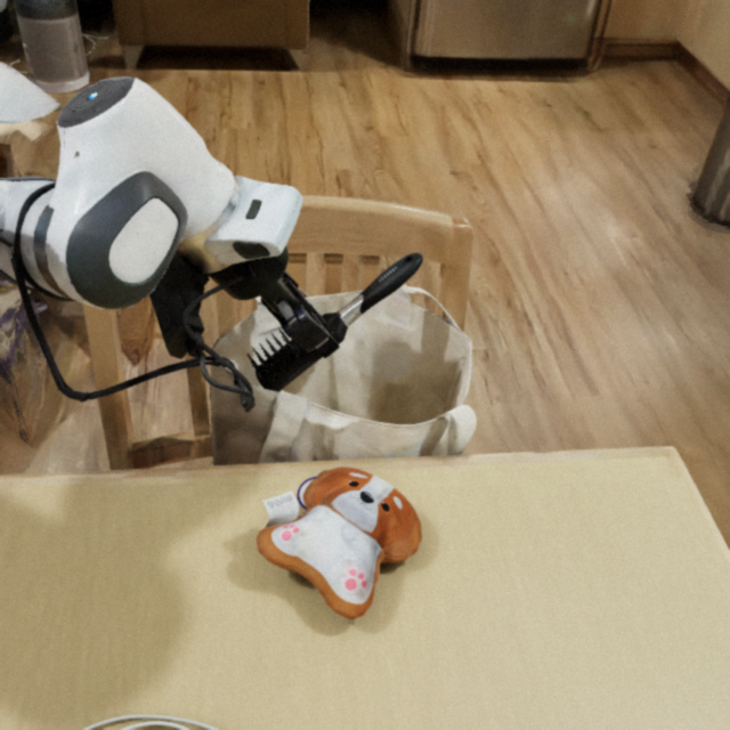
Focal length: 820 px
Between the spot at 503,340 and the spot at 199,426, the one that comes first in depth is the spot at 199,426.
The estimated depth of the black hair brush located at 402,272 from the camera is 2.9 feet.
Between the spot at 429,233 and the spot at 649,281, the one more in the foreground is the spot at 429,233.
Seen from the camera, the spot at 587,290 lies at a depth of 7.8 feet.
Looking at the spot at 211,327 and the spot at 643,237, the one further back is the spot at 643,237.
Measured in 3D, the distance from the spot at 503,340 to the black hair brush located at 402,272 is 4.4 feet.
